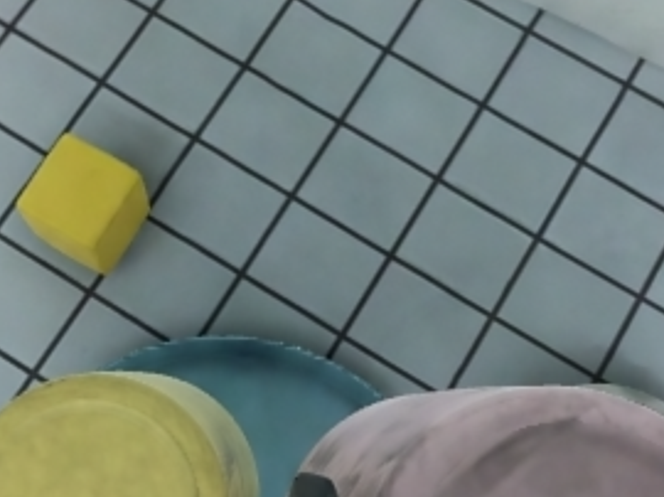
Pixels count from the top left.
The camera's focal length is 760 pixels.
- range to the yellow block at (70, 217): 26.9 cm
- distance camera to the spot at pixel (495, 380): 30.5 cm
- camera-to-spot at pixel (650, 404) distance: 29.1 cm
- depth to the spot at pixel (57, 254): 29.9 cm
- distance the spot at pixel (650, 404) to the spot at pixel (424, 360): 8.3 cm
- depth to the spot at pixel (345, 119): 33.2 cm
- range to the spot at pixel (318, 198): 32.0 cm
